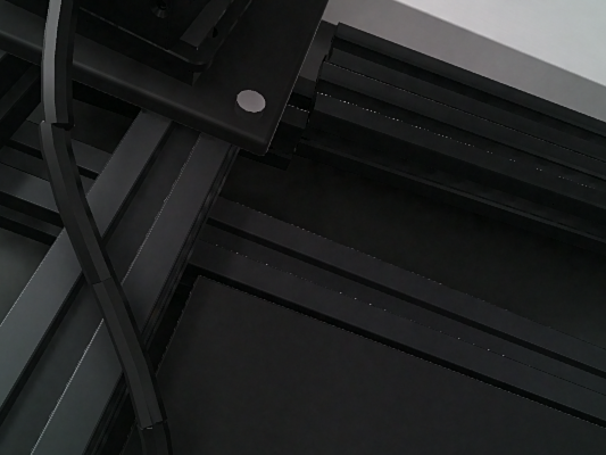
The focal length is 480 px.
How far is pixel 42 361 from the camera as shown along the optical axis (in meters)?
0.11

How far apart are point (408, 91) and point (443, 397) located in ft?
0.41

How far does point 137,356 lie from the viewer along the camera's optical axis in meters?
0.11

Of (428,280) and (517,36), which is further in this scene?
(517,36)

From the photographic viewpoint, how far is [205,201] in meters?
0.14

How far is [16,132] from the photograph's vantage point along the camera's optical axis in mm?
165

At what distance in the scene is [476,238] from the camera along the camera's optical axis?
26.4 cm

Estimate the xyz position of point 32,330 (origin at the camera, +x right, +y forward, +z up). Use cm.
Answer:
(-6.2, 10.9, -2.4)

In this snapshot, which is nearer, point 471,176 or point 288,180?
point 471,176

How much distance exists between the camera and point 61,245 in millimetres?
121

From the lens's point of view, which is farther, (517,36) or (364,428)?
(517,36)

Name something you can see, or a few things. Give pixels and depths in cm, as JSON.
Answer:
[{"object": "black cable", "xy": [146, 377], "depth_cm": 10.8}]

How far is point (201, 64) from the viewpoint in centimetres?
13.5

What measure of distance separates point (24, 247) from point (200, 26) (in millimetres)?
117

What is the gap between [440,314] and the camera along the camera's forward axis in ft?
0.61

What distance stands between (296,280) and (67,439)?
8.7 centimetres

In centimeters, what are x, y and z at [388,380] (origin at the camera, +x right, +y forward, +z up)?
(2.7, 15.4, -4.9)
